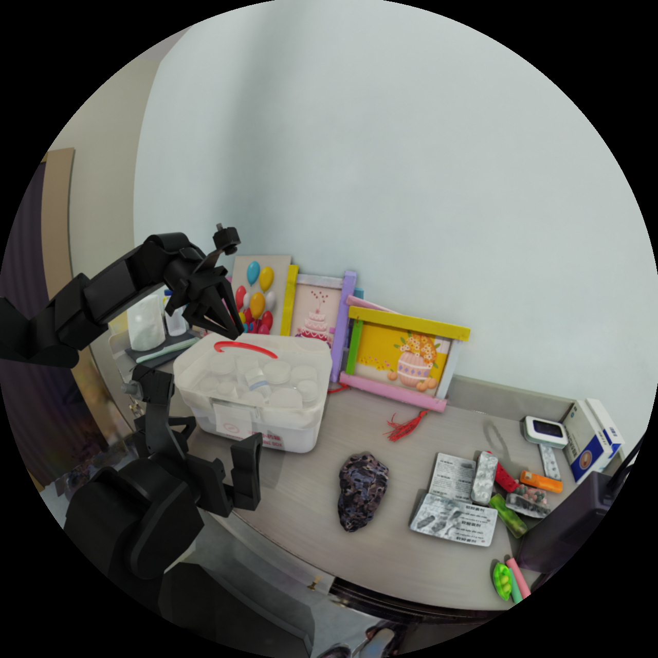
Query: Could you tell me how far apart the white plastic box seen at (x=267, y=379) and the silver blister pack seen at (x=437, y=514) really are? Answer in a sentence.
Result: A straight line from the white plastic box seen at (x=267, y=379) to the silver blister pack seen at (x=437, y=514) would be 25.0 cm long.
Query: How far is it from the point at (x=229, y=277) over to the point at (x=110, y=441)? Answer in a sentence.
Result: Measured point to point, the point at (x=229, y=277) and the point at (x=110, y=441) are 172.4 cm apart.
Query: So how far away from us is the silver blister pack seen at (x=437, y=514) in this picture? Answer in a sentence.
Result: The scene depth at the silver blister pack seen at (x=437, y=514) is 17.6 cm.
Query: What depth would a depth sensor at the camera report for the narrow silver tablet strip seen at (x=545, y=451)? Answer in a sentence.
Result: Along the camera's viewing axis, the narrow silver tablet strip seen at (x=545, y=451) is 21.9 cm out.
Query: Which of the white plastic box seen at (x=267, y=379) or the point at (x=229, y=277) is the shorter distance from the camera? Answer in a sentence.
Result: The nearer to the camera, of the white plastic box seen at (x=267, y=379) and the point at (x=229, y=277), is the white plastic box seen at (x=267, y=379).
